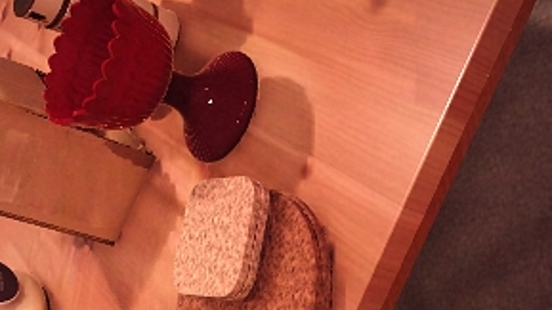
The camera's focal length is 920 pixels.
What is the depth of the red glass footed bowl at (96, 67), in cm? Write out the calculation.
Physical size ≈ 19.5 cm
Opposite edges: (53, 39), (244, 134)
Apparent size = √((244 - 53)² + (134 - 39)²) = 213 px
Depth = focal length × physical size / apparent size = 920 × 19.5 / 213 = 84.2 cm
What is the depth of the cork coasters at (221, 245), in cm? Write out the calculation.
Physical size ≈ 10.1 cm
Opposite edges: (211, 298), (236, 176)
Apparent size = √((236 - 211)² + (298 - 176)²) = 125 px
Depth = focal length × physical size / apparent size = 920 × 10.1 / 125 = 74.3 cm
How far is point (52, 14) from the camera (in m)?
0.906
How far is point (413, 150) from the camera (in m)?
0.656
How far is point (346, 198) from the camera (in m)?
0.702
